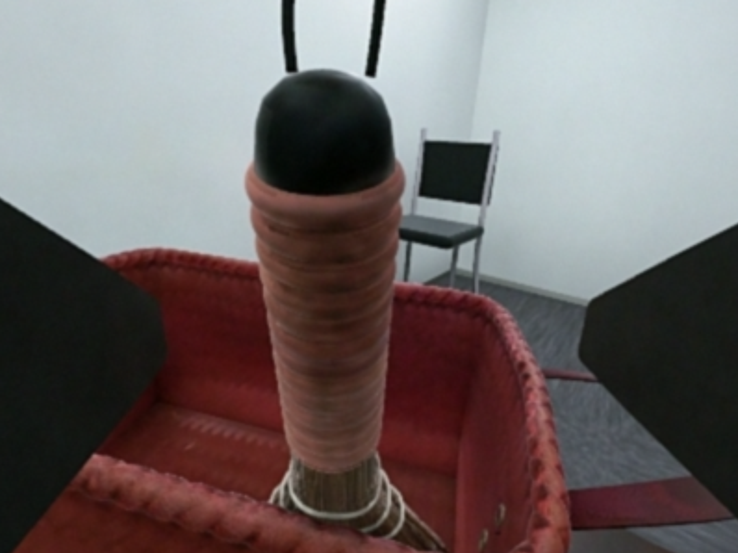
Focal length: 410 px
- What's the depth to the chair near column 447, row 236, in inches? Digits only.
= 73.5
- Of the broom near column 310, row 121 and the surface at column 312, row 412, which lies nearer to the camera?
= broom near column 310, row 121
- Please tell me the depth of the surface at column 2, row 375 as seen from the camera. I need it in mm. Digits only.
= 38
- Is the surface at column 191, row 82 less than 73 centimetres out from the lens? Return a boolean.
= False
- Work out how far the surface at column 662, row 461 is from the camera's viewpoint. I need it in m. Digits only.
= 1.546
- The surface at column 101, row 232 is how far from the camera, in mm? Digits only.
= 1138
